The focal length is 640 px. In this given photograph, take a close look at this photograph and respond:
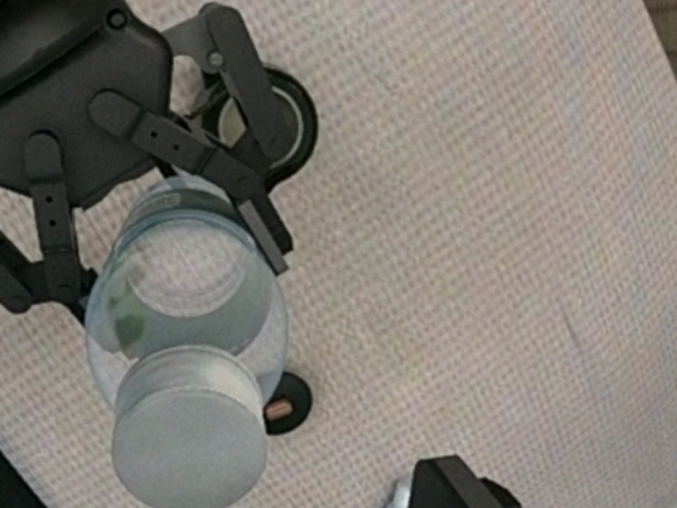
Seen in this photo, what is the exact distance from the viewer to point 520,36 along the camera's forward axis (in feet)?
1.719

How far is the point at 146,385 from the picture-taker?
0.123 metres

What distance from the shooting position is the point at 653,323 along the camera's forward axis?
0.635 m

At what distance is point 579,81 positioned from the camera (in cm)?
54.9

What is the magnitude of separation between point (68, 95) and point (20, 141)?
0.076ft

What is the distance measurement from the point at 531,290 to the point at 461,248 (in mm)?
90

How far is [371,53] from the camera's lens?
49.4 centimetres

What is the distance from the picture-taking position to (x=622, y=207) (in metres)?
0.590

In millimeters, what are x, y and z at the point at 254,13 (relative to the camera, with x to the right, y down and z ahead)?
(-61, -185, 464)

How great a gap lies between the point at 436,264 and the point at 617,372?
26.2cm

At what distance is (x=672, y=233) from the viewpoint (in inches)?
24.27

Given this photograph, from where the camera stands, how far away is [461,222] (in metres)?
0.547

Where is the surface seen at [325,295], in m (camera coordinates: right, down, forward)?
(-0.010, 0.035, 0.531)

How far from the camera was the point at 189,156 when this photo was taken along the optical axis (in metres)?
0.210

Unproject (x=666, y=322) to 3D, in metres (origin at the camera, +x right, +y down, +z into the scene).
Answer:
(0.362, 0.084, 0.641)
